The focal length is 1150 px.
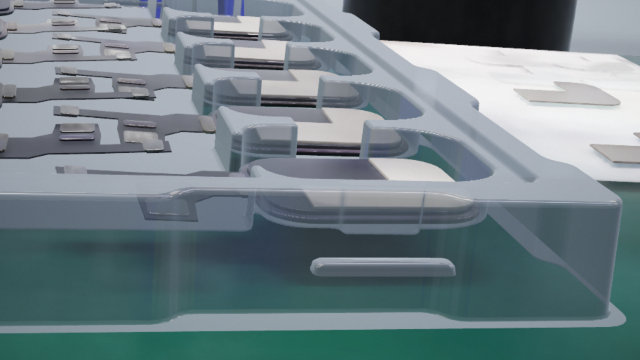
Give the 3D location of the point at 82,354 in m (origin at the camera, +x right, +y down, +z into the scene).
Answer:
(-0.038, 0.028, 0.181)

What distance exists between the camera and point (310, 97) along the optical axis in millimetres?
306

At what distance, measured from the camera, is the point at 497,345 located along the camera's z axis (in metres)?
0.199

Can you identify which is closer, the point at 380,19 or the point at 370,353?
the point at 370,353

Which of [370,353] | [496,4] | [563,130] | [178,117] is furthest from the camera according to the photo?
[496,4]

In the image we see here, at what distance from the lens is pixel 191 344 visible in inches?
7.41

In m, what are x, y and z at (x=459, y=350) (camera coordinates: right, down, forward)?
(0.024, 0.029, 0.195)

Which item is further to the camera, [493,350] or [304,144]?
[304,144]

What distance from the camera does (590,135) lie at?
13.49 inches

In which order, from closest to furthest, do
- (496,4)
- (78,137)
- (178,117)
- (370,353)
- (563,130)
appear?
(370,353) → (78,137) → (178,117) → (563,130) → (496,4)

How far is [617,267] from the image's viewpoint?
0.242 metres

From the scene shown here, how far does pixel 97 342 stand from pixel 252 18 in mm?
250

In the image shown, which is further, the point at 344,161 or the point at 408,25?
the point at 408,25

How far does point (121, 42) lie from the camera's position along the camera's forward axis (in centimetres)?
35.8

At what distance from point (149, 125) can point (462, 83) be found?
165mm

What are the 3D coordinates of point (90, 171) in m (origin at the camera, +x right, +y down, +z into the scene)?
(-0.045, -0.002, 0.225)

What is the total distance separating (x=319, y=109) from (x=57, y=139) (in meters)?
0.074

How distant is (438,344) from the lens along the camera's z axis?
7.75 inches

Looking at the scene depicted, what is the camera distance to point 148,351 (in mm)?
184

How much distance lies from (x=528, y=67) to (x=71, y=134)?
0.231m

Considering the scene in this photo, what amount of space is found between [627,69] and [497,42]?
0.478 feet

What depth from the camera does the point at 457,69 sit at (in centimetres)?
42.6
